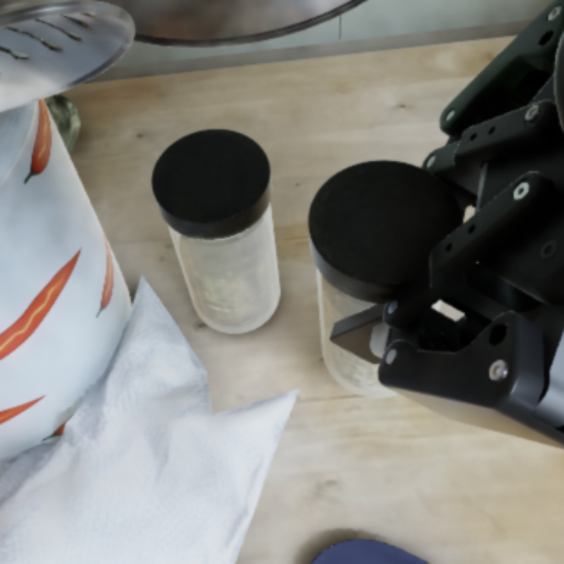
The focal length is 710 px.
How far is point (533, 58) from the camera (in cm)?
22.1
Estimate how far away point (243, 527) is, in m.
0.27
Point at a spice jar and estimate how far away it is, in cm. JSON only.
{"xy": [229, 288], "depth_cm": 32.2}
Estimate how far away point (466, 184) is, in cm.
23.8
